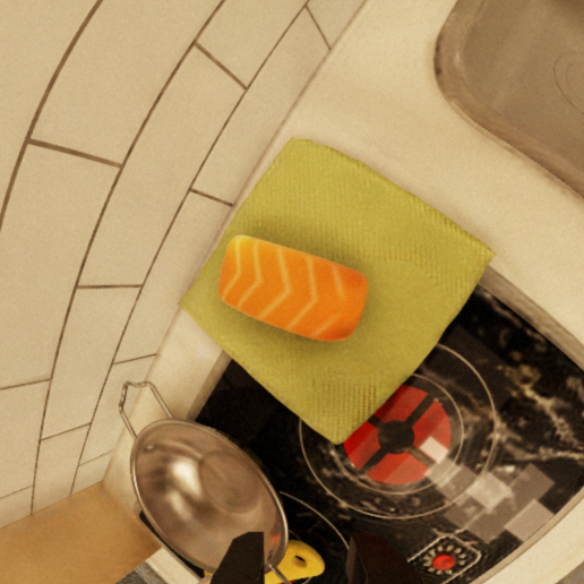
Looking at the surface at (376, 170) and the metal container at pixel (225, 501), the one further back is the metal container at pixel (225, 501).
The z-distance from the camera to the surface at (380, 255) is 13.6 centimetres.
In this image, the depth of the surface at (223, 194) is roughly 15.9 centimetres.
